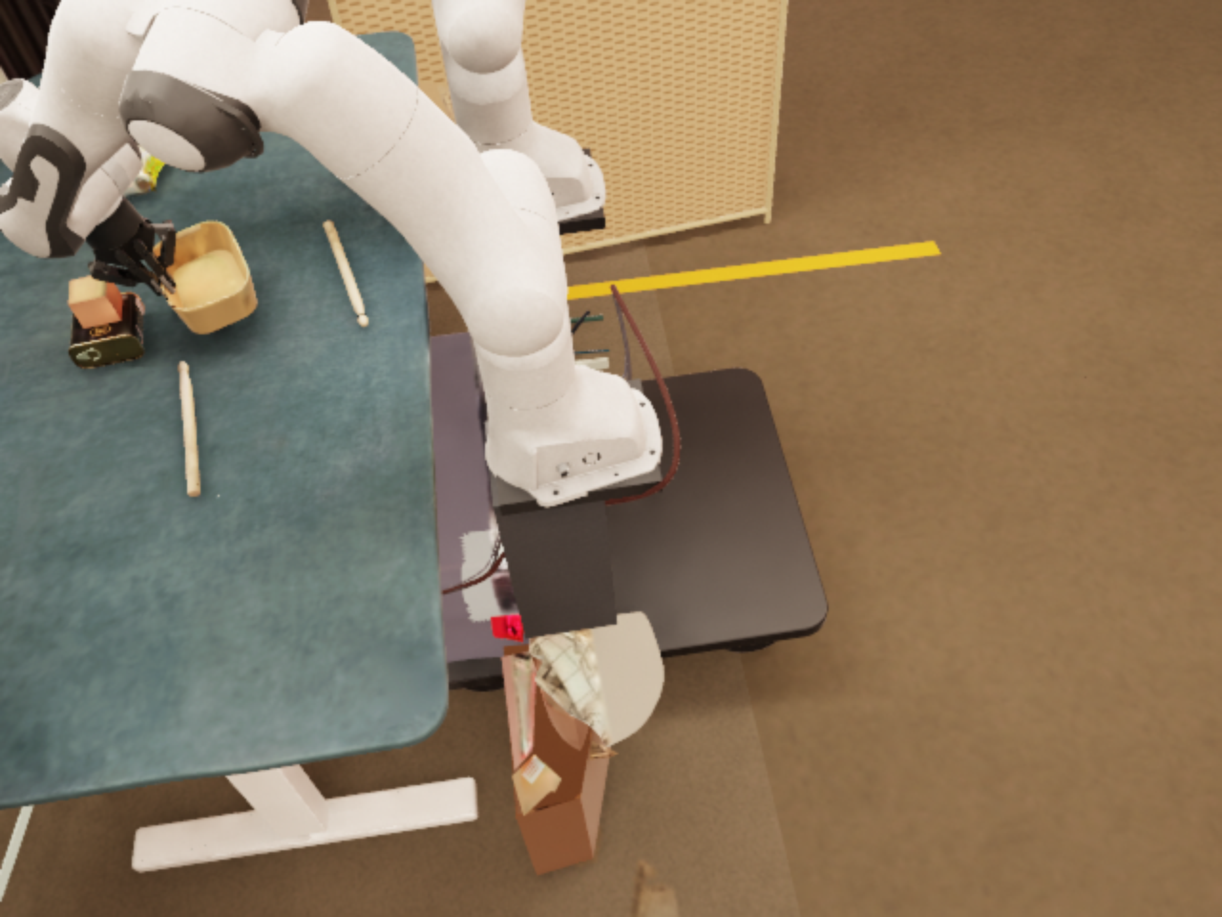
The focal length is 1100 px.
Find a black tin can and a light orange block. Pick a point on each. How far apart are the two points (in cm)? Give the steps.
Black tin can: at (123, 344), depth ~ 153.4 cm
Light orange block: at (84, 302), depth ~ 150.0 cm
Offset across the image ~ 6.6 cm
Depth offset = 153.4 - 150.0 = 3.4 cm
Distance = sqrt(offset across the image**2 + depth offset**2) = sqrt(6.6**2 + 3.4**2) = 7.4 cm
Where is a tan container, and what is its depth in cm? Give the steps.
Pixel: (205, 306)
Edge pixels: (164, 295), (244, 261)
Apparent size = sqrt((244 - 164)**2 + (295 - 261)**2) = 87 px
True size ~ 12.0 cm
Depth = focal length * true size / apparent size = 1100 * 12.0 / 87 = 151.7 cm
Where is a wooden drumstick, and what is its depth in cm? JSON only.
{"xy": [191, 463], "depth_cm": 141.9}
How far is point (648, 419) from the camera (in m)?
1.41
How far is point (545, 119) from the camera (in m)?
2.36
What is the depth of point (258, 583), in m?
1.32
